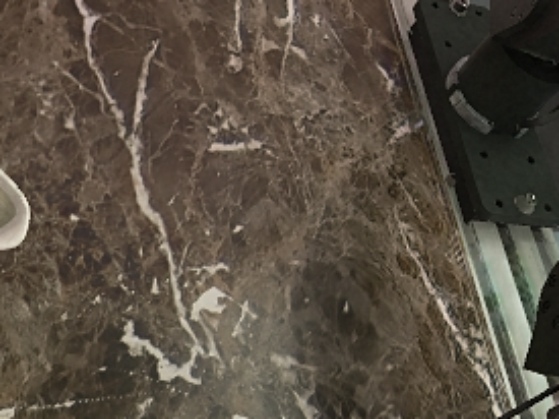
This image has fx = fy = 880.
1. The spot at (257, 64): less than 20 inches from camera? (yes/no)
No
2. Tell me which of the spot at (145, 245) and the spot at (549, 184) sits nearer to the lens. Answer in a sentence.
From the camera's viewpoint, the closer of the spot at (145, 245) and the spot at (549, 184) is the spot at (145, 245).
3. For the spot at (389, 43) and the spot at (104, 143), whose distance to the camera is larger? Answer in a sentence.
For the spot at (389, 43) versus the spot at (104, 143), the deeper object is the spot at (389, 43).
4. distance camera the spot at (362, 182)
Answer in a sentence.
The distance from the camera to the spot at (362, 182) comes out to 23.5 inches.
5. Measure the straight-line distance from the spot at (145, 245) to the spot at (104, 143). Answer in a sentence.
Taking depth into account, the spot at (145, 245) and the spot at (104, 143) are 2.8 inches apart.
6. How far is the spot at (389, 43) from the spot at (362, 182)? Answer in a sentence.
The 3D distance between the spot at (389, 43) and the spot at (362, 182) comes to 5.7 inches.
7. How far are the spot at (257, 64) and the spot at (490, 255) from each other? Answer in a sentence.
The distance of the spot at (257, 64) from the spot at (490, 255) is about 8.2 inches.
